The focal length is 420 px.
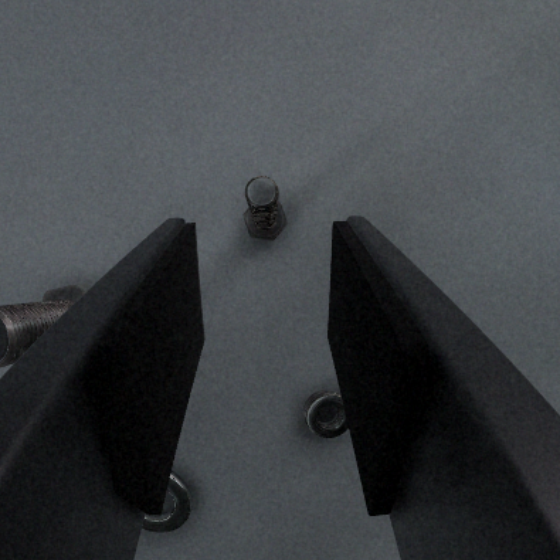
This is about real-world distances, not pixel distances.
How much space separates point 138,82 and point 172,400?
0.165 m

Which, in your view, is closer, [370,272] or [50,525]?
[50,525]

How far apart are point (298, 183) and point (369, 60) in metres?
0.071

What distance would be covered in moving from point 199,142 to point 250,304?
0.242 ft

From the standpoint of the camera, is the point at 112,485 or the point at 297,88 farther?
the point at 297,88

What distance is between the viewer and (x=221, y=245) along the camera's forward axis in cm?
17.5

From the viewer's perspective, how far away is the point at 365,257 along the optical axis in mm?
65

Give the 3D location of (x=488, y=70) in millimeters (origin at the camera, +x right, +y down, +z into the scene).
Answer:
(105, -107, 177)

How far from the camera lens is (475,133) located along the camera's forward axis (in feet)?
0.581

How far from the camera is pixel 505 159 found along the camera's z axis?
177mm

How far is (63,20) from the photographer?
17.3 centimetres

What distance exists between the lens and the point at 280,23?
0.575 ft

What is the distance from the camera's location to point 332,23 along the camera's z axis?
17.6 centimetres

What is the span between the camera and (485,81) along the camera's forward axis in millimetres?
177

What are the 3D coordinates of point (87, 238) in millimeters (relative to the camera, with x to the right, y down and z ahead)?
(-86, -18, 174)

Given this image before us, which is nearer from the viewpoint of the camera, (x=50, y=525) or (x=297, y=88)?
(x=50, y=525)
